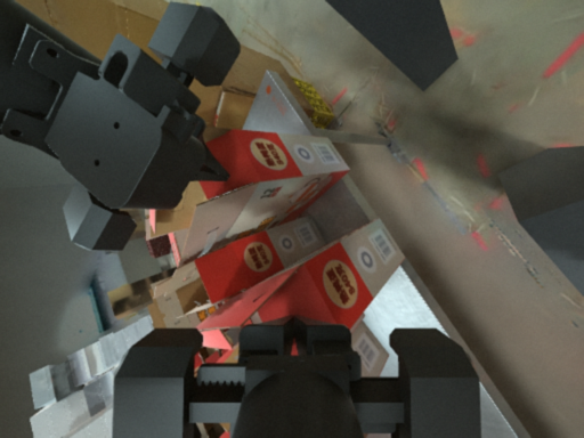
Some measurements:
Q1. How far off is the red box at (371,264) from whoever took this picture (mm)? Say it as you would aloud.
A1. two hundred seventy-nine millimetres

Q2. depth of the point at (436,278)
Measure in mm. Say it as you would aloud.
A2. one thousand fourteen millimetres

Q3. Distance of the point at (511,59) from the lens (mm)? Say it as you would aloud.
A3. six hundred seventy-seven millimetres

